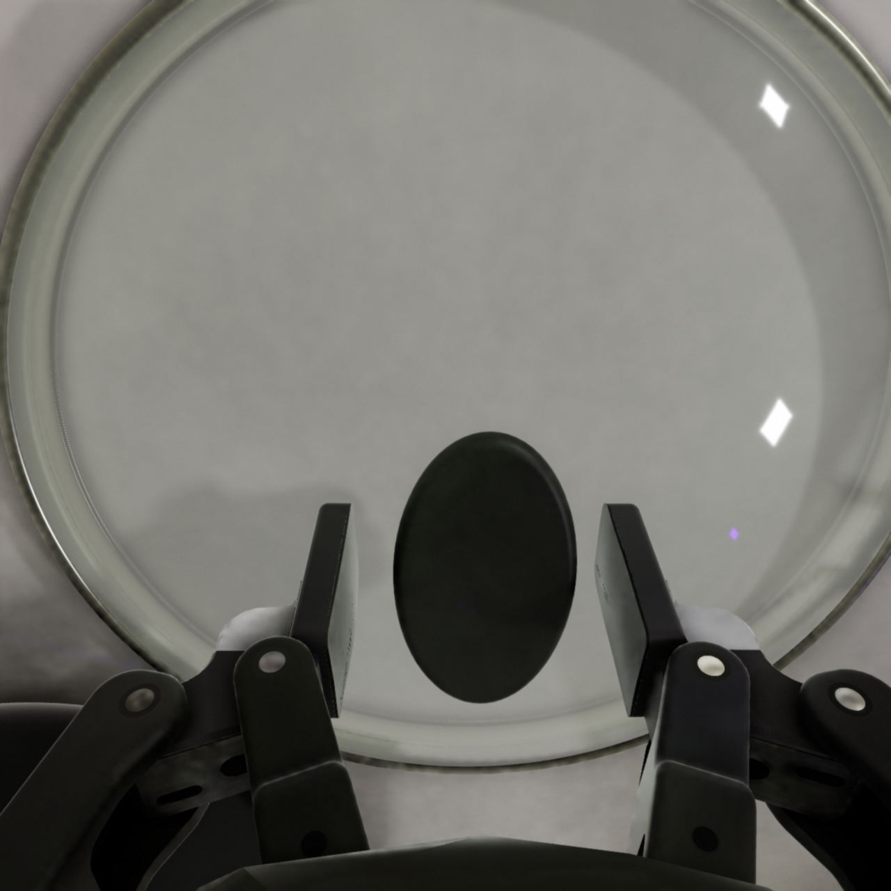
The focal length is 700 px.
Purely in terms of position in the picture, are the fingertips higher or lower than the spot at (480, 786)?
Higher

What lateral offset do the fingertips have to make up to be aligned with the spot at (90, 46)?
8.2 cm left

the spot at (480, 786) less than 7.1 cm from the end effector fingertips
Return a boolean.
False

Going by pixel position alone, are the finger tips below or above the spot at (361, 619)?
Above

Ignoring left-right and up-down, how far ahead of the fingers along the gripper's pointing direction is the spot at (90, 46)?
5.3 cm

